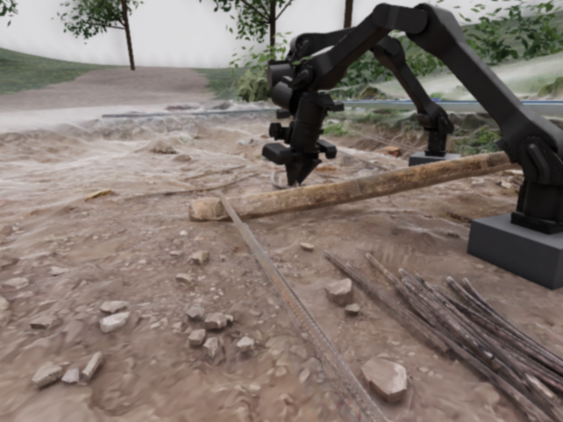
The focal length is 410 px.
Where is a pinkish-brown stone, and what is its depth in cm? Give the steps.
Pixel: (376, 372)
Edges: (373, 391), (397, 364)
Apparent size = √((397 − 373)² + (391 − 364)²) = 36 px
Physical size ≈ 3.3 cm
Depth = focal length × physical size ÷ apparent size = 410 × 3.3 ÷ 36 = 37.6 cm
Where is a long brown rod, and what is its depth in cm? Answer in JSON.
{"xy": [377, 418], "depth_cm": 25.9}
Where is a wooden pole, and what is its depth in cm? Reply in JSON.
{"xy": [307, 202], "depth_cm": 81.8}
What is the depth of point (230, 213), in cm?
68.8
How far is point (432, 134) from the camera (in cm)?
127.7
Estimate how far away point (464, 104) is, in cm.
181.1
